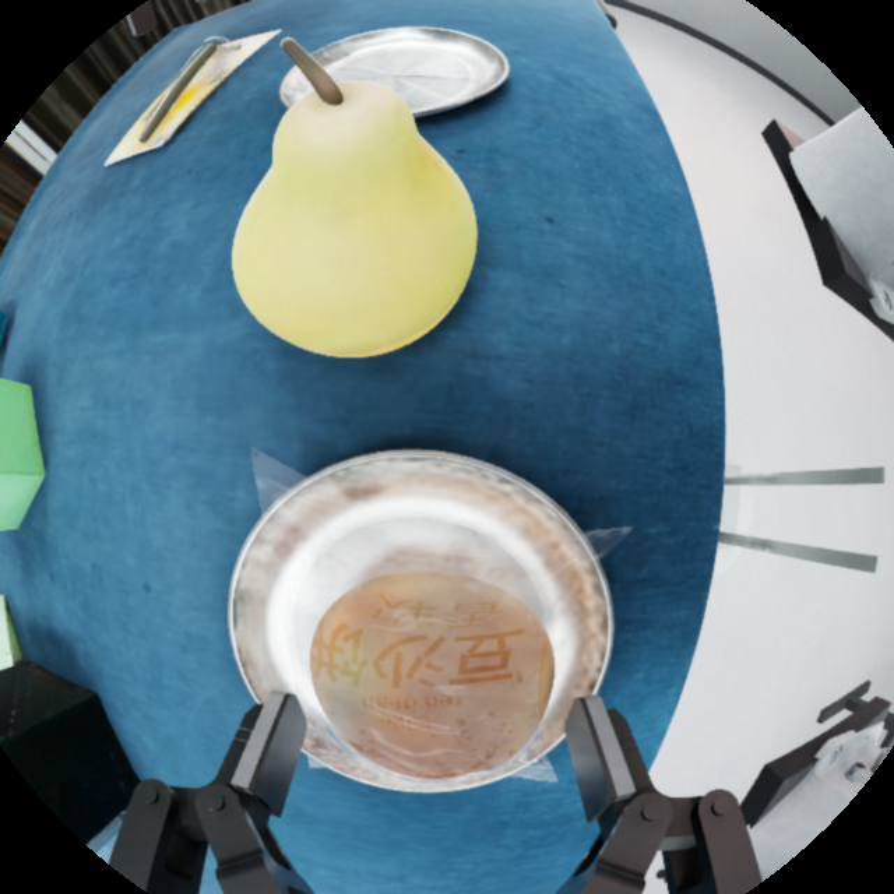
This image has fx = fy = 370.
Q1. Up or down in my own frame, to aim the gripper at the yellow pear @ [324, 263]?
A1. up

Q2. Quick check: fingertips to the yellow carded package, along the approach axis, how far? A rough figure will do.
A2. 12 centimeters

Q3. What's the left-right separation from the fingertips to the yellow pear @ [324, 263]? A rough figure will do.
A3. 2 centimeters left

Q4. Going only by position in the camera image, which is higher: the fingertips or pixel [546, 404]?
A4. pixel [546, 404]

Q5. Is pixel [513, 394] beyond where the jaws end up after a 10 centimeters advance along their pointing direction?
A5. no

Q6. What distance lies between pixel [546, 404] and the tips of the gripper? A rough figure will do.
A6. 11 centimeters

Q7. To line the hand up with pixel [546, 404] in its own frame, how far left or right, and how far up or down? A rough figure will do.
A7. 4 centimeters right, 9 centimeters up

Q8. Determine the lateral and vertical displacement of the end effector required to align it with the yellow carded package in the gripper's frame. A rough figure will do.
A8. 20 centimeters left, 28 centimeters up

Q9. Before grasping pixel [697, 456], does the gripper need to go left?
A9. no

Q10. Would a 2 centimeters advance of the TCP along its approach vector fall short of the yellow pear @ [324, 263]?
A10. no

